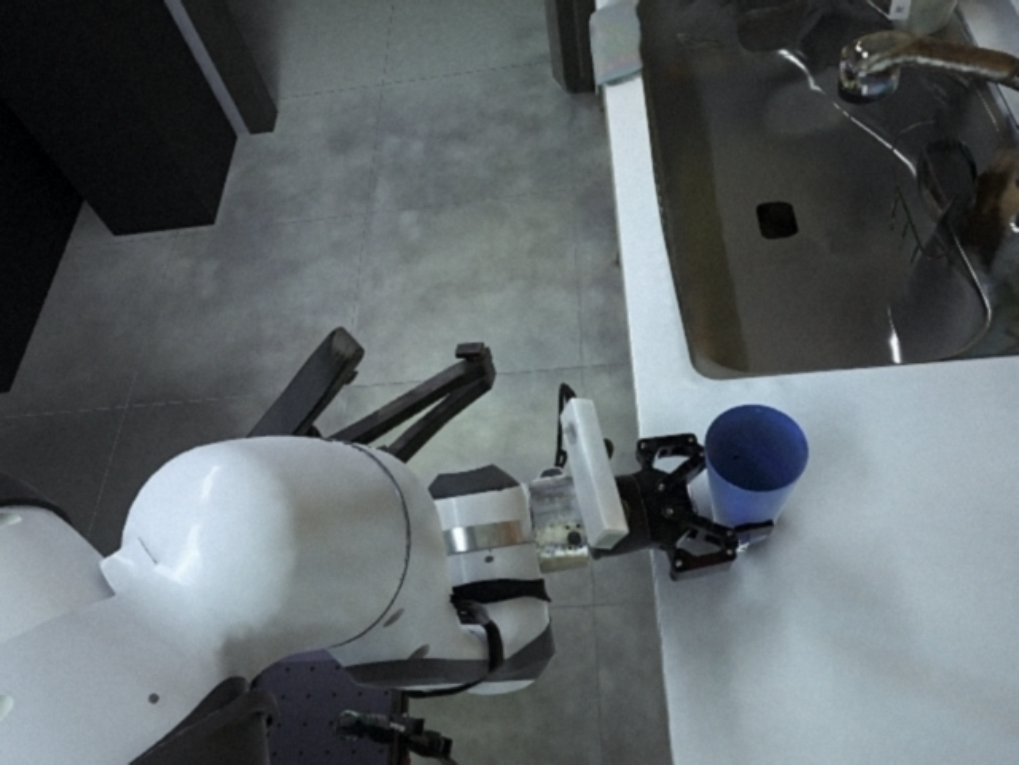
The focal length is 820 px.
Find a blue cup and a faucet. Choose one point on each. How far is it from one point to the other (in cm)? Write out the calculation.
Blue cup: pixel (761, 485), depth ~ 82.2 cm
Faucet: pixel (889, 50), depth ~ 82.5 cm
Gap across the image ~ 45.5 cm
Depth gap = 82.5 - 82.2 = 0.3 cm
Total distance = sqrt(gap across the image**2 + depth gap**2) = sqrt(45.5**2 + 0.3**2) = 45.5 cm
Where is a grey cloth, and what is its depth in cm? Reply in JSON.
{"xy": [626, 37], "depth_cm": 127.6}
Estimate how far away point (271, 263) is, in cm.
235.2
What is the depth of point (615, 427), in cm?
189.1
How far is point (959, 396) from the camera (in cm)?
87.4
